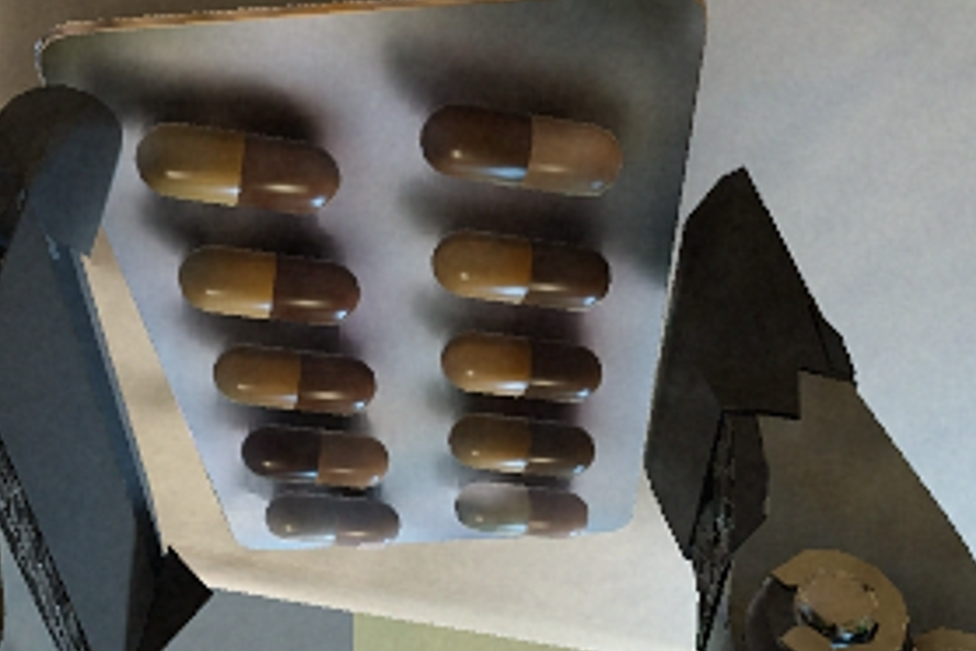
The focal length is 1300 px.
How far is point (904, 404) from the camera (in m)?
0.211
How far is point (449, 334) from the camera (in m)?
0.141
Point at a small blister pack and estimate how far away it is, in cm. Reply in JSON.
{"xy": [376, 379], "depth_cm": 14.8}
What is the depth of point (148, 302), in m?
0.135
